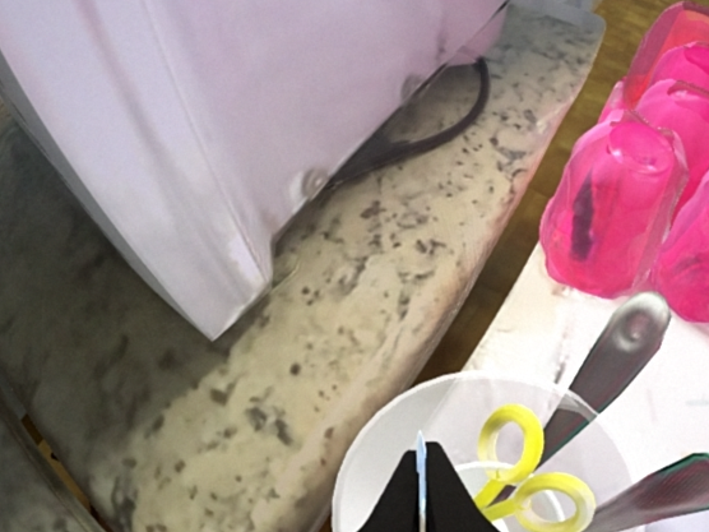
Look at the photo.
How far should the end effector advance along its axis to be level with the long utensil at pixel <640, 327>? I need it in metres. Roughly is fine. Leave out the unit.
0.05
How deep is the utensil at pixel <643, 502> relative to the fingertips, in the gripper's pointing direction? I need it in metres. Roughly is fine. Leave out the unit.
0.02
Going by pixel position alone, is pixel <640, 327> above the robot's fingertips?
yes
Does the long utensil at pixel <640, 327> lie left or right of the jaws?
right
